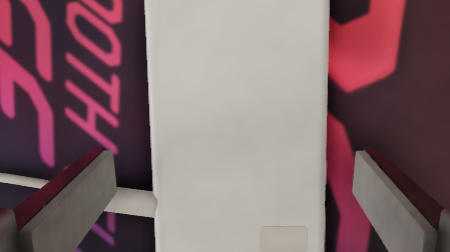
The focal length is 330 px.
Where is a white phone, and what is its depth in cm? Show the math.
Location: (227, 177)
Opposite edges: (149, 109), (326, 109)
Size in the image = 326 − 149 = 177 px
Real size ≈ 7.1 cm
Distance = focal length × real size / size in the image = 330 × 7.1 / 177 = 13.2 cm
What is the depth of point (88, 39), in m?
0.138
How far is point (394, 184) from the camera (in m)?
0.097
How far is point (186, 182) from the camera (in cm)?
13.6
